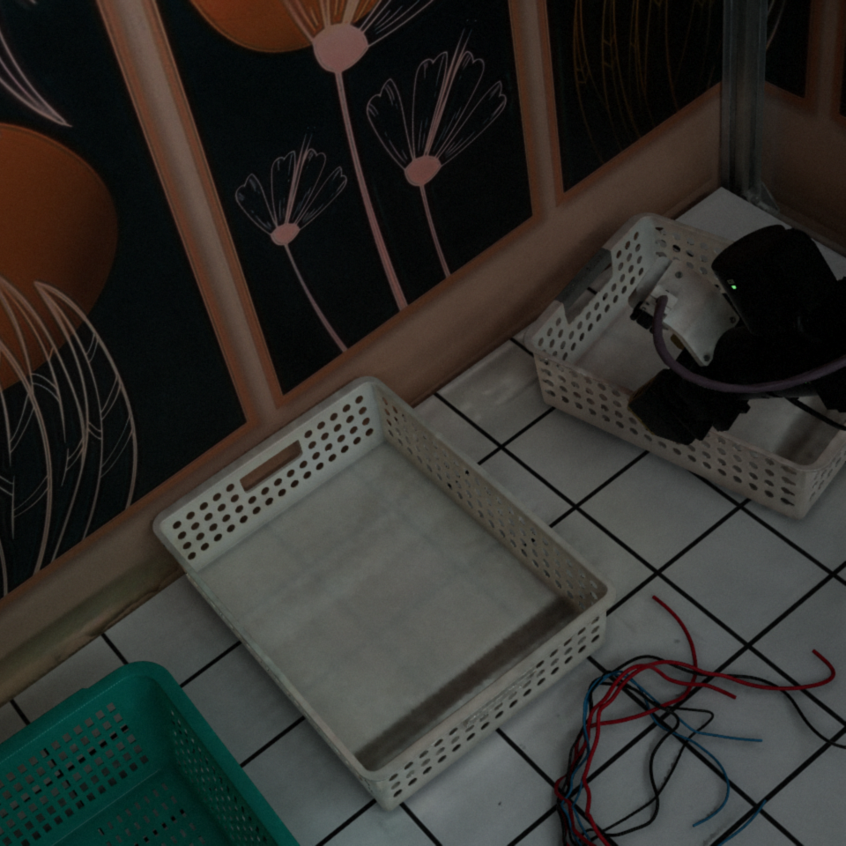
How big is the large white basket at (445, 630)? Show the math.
Physical size: about 25.9 cm
Edges: (268, 674), (496, 481)
Apparent size = sqrt((496 - 268)^2 + (674 - 481)^2) = 299 px
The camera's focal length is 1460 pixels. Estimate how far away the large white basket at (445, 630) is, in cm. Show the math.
Depth = focal length * physical size / apparent size = 1460 * 25.9 / 299 = 126.5 cm
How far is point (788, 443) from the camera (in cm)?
130.4
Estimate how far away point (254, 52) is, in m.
1.093
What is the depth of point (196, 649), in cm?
130.1
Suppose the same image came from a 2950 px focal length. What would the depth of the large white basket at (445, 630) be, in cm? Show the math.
Depth = focal length * physical size / apparent size = 2950 * 25.9 / 299 = 255.5 cm
